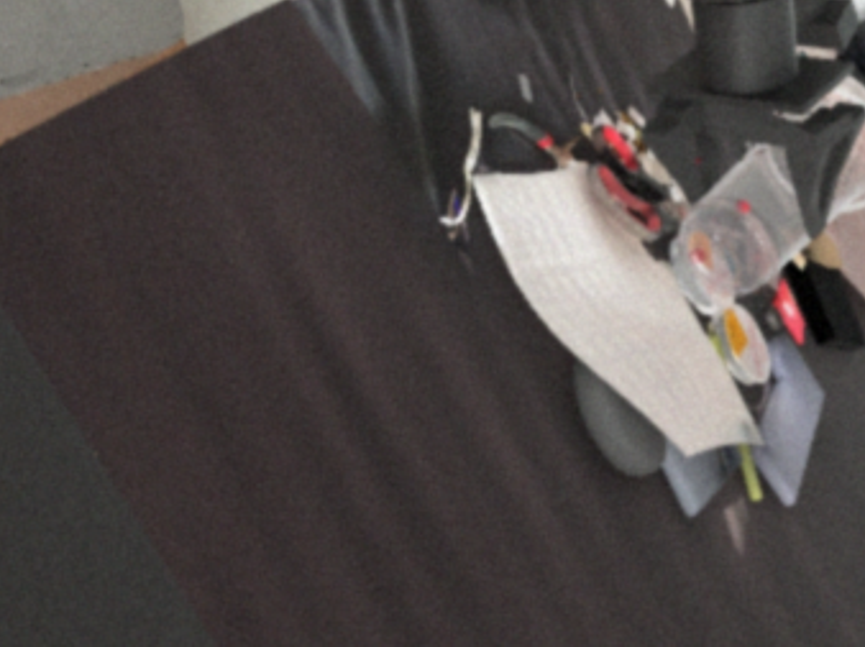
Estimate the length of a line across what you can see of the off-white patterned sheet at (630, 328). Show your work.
Physical size ≈ 21.7 cm
Edge pixels: (512, 173), (718, 444)
Apparent size = √((718 - 512)² + (444 - 173)²) = 340 px
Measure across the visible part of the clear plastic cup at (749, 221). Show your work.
Physical size ≈ 6.1 cm
Edge pixels: (714, 186), (788, 260)
Apparent size = √((788 - 714)² + (260 - 186)²) = 105 px
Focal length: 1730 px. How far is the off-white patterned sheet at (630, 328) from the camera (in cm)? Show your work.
Depth = focal length · physical size / apparent size = 1730 · 21.7 / 340 = 110.4 cm
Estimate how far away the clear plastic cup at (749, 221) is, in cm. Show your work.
Depth = focal length · physical size / apparent size = 1730 · 6.1 / 105 = 100.5 cm
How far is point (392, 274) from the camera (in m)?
0.963
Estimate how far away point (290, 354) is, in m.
0.860
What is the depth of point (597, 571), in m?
1.005
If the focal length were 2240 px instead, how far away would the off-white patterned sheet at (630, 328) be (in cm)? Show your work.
Depth = focal length · physical size / apparent size = 2240 · 21.7 / 340 = 143.0 cm
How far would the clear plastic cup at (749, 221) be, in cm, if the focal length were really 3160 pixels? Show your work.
Depth = focal length · physical size / apparent size = 3160 · 6.1 / 105 = 183.6 cm
